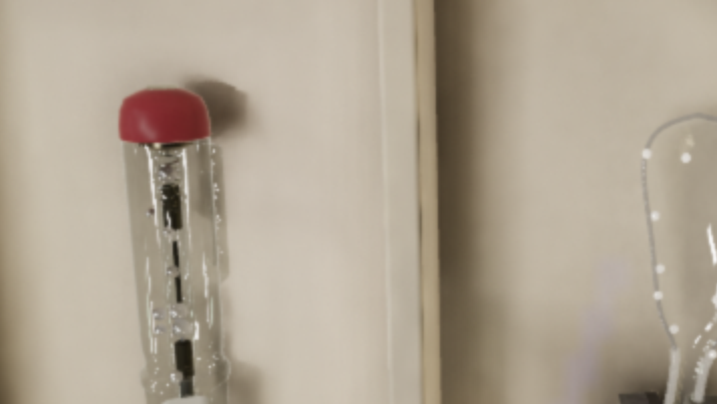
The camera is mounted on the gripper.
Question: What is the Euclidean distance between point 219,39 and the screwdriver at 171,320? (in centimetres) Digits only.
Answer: 4.9

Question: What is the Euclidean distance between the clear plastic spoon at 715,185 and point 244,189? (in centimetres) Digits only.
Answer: 8.4

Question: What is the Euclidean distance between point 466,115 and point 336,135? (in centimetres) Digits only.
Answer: 2.4

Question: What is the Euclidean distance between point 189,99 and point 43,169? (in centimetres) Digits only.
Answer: 3.6

